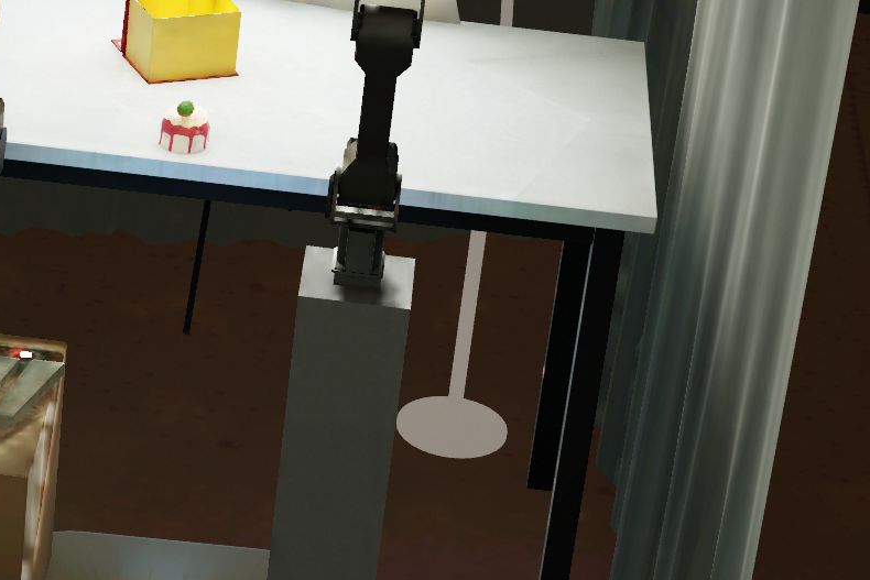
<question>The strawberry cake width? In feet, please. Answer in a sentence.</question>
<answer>A gripper closing on the strawberry cake needs an opening of about 0.2 feet.</answer>
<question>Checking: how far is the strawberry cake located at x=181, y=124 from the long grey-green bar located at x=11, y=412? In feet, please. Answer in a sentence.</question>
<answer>The real-world distance between the strawberry cake located at x=181, y=124 and the long grey-green bar located at x=11, y=412 is approximately 1.6 feet.</answer>
